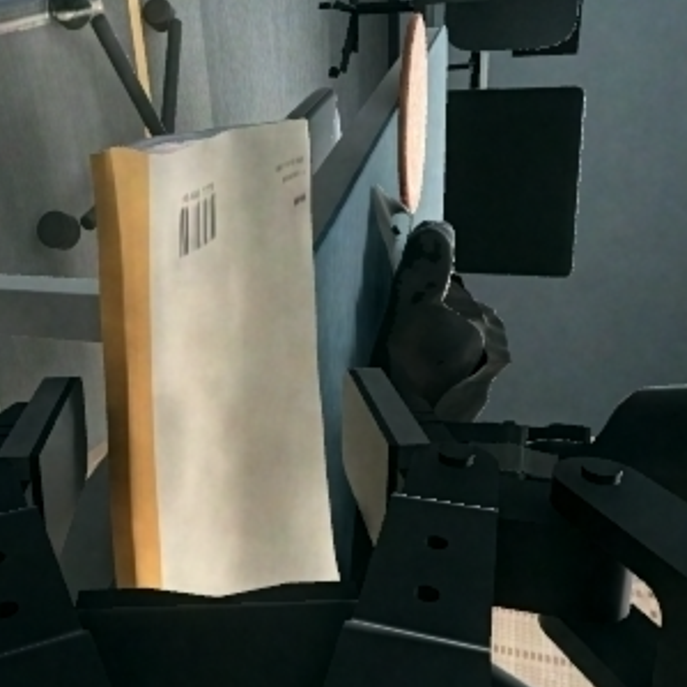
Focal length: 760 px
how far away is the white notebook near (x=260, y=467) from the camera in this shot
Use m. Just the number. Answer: 0.228
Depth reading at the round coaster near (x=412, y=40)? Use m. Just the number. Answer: 0.550
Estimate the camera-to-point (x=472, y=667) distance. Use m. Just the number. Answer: 0.064
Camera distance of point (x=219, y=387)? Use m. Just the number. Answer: 0.187
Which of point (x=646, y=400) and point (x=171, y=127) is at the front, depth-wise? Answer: point (x=646, y=400)
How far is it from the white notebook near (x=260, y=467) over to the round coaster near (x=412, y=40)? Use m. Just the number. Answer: 0.418
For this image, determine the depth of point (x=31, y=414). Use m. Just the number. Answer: 0.125
